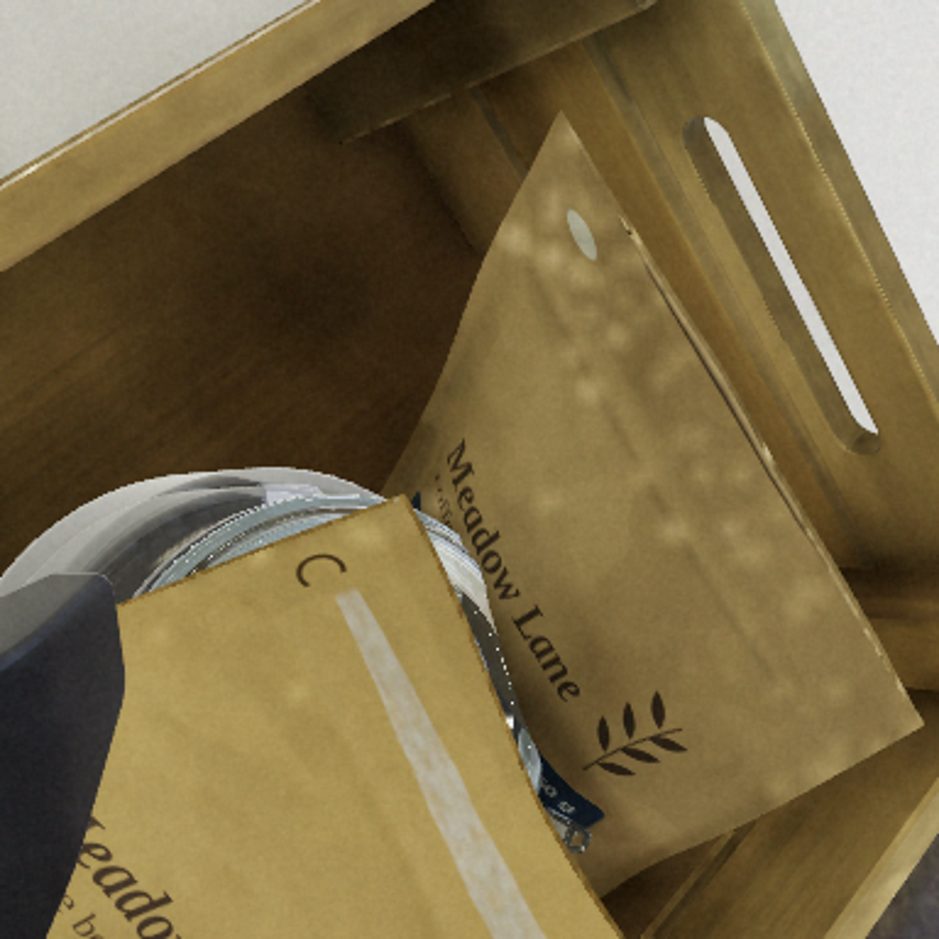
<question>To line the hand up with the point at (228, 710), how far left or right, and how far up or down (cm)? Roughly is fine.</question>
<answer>left 7cm, then down 7cm</answer>
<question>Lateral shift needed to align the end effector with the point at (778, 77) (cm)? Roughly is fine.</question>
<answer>right 3cm</answer>
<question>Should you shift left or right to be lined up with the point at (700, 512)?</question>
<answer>right</answer>
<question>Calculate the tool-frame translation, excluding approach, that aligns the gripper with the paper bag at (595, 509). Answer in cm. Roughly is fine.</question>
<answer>left 1cm, then down 6cm</answer>
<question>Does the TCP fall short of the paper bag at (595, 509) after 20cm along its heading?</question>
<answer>no</answer>
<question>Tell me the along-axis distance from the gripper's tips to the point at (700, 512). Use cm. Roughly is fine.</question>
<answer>14cm</answer>
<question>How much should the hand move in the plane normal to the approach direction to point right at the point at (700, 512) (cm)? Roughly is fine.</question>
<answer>right 1cm, then down 6cm</answer>
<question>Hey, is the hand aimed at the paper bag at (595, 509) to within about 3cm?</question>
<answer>no</answer>
